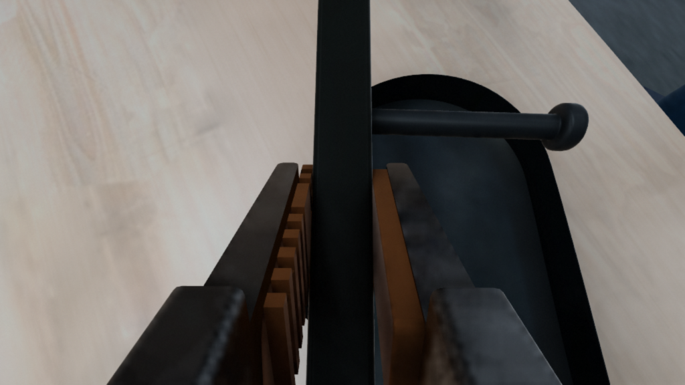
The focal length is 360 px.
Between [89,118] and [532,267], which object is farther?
[89,118]

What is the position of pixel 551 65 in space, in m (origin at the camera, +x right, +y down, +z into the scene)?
(0.179, -0.109, 0.306)

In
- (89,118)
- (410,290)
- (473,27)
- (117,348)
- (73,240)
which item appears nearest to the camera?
(410,290)

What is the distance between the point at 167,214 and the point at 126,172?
0.166 ft

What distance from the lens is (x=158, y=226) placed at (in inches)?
10.51

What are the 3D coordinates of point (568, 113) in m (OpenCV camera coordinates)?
(0.042, -0.015, 0.067)

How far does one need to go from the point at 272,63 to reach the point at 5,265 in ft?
0.83

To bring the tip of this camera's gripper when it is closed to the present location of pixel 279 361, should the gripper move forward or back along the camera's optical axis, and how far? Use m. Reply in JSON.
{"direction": "back", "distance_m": 0.033}

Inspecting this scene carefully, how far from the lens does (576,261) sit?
217 mm

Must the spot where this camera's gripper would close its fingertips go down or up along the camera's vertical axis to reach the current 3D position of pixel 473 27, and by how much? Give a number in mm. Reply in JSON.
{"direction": "up", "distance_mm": 148}

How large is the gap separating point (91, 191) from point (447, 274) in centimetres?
31.2

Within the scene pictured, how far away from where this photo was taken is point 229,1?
12.95 inches

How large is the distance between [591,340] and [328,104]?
22.8cm

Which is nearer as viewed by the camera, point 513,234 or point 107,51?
point 513,234

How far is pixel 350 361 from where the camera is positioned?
0.183 feet

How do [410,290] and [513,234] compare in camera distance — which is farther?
[513,234]

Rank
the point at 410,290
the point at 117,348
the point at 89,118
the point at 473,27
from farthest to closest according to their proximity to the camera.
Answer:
the point at 473,27, the point at 89,118, the point at 117,348, the point at 410,290

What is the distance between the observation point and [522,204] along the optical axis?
0.850 feet

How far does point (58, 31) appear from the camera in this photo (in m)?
0.32

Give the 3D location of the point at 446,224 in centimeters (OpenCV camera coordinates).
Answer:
(7.4, 2.3, 25.5)

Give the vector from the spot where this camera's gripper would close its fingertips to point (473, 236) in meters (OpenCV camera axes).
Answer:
(0.093, 0.030, 0.180)

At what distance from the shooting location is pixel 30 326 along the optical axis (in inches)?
9.71

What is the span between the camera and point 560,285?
9.10 inches

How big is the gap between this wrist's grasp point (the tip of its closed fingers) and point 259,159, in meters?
0.22

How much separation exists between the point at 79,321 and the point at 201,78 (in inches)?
8.07

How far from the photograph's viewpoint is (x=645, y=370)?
235mm

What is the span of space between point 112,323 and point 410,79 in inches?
10.68
